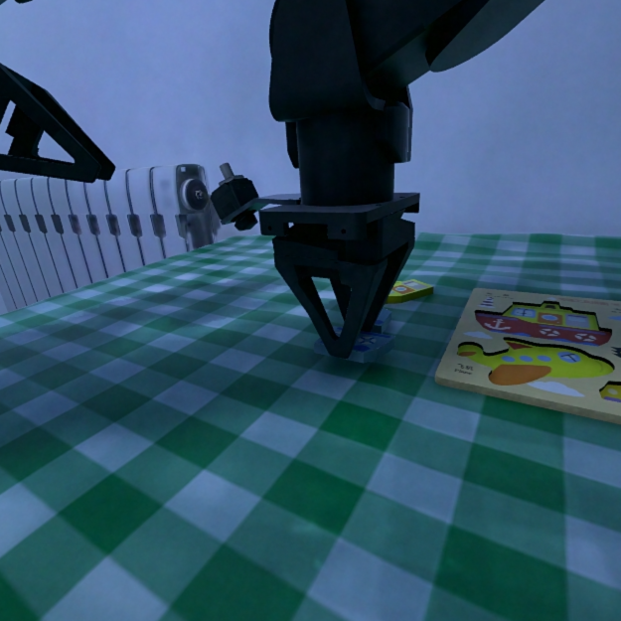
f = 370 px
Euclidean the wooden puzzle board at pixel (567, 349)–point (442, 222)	40.1cm
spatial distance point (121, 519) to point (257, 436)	7.1cm
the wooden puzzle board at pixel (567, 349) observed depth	25.6cm
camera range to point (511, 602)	12.0cm
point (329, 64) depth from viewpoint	17.0cm
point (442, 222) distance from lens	61.5cm
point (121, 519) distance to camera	15.8cm
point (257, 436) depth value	20.2cm
